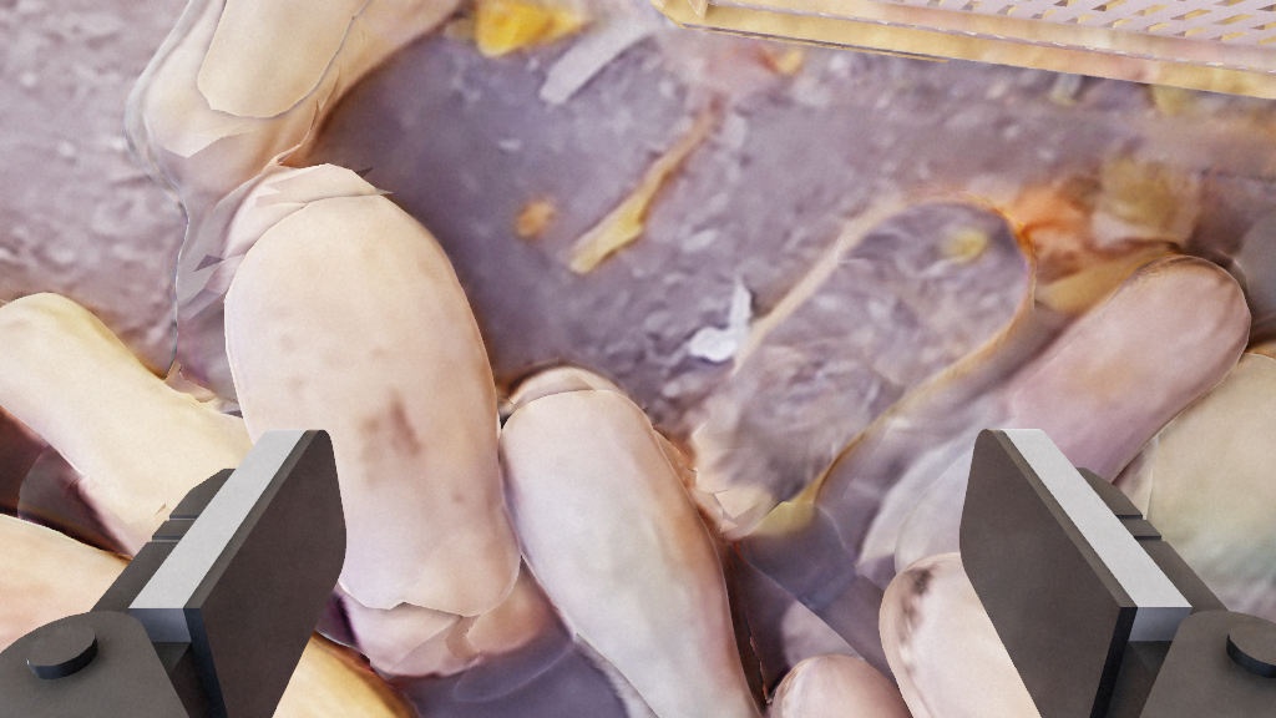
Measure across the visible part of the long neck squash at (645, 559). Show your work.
True size ≈ 11.1 cm
Edges: (557, 606), (706, 527)
Apparent size = √((706 - 557)² + (606 - 527)²) = 169 px
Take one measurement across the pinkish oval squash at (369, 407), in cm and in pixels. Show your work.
True size ≈ 25.7 cm
Edges: (318, 200), (419, 605)
Apparent size = √((419 - 318)² + (605 - 200)²) = 417 px
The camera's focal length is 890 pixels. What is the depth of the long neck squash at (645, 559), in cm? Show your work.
Distance = focal length · true size / apparent size = 890 · 11.1 / 169 = 58.5 cm
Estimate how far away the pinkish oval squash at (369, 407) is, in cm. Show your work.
Distance = focal length · true size / apparent size = 890 · 25.7 / 417 = 54.9 cm
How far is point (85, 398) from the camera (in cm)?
61.5
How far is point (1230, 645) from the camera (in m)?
0.075
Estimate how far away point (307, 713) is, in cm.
58.1
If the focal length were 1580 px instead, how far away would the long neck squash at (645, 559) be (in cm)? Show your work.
Distance = focal length · true size / apparent size = 1580 · 11.1 / 169 = 103.8 cm
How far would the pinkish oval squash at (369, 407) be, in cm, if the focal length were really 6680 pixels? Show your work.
Distance = focal length · true size / apparent size = 6680 · 25.7 / 417 = 411.7 cm
